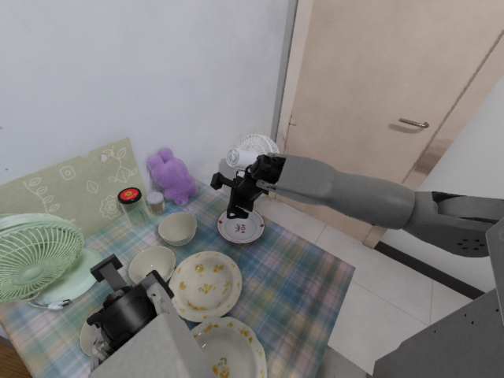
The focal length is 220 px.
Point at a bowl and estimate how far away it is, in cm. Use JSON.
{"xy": [172, 231], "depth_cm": 81.4}
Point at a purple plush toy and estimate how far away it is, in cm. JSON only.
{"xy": [167, 173], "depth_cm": 87.3}
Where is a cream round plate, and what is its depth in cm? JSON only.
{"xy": [209, 297], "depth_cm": 65.9}
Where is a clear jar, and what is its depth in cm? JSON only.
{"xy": [135, 211], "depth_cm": 77.7}
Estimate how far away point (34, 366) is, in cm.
52.1
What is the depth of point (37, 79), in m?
0.527
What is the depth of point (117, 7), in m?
0.597
